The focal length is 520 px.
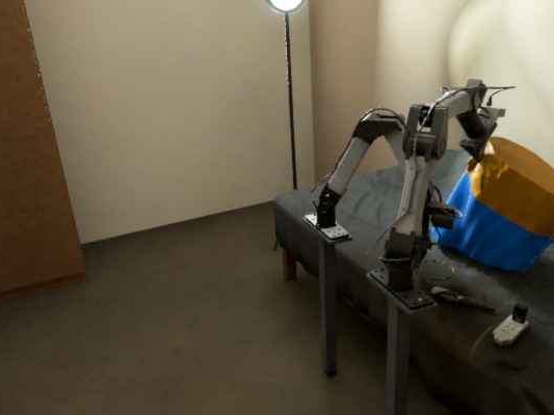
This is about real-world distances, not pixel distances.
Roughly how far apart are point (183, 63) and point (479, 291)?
85.62 inches

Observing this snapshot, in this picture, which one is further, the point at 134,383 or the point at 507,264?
the point at 134,383

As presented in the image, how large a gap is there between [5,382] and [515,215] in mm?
1947

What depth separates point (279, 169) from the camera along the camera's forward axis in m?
3.562

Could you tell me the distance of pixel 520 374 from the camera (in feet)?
4.142

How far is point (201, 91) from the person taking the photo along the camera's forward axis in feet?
10.360

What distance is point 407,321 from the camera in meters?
1.395

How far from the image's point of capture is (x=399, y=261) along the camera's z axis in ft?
4.380

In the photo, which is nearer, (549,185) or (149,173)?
(549,185)

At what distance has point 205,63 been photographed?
10.210ft

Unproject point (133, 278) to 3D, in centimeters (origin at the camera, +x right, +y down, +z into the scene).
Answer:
(-75.3, 37.3, 273.2)

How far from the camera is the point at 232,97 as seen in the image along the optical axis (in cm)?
325.1

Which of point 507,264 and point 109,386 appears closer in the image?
point 507,264

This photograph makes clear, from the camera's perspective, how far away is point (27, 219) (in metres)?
2.479

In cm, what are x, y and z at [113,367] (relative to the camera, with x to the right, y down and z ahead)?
(-65.2, 64.1, 208.0)

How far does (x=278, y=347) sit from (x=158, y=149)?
5.108 ft

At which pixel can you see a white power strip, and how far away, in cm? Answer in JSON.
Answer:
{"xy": [502, 333], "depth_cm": 134.6}

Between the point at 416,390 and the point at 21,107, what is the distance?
79.40 inches
